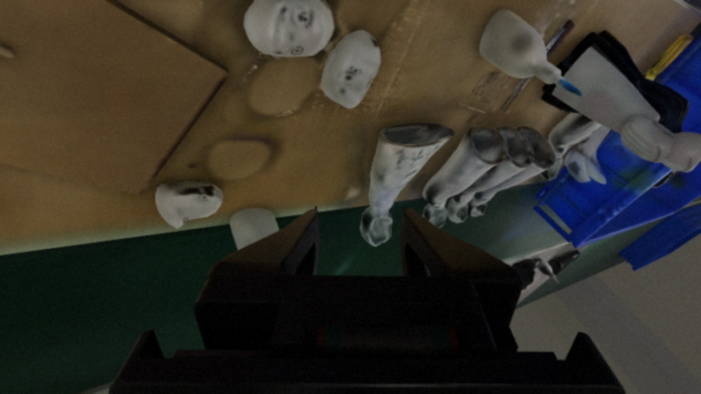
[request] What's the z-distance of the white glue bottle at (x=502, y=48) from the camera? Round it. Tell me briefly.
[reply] It's 14 inches away.
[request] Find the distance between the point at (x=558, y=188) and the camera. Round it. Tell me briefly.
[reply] Roughly 29 inches.
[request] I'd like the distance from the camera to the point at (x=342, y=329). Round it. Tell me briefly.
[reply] 3 inches.
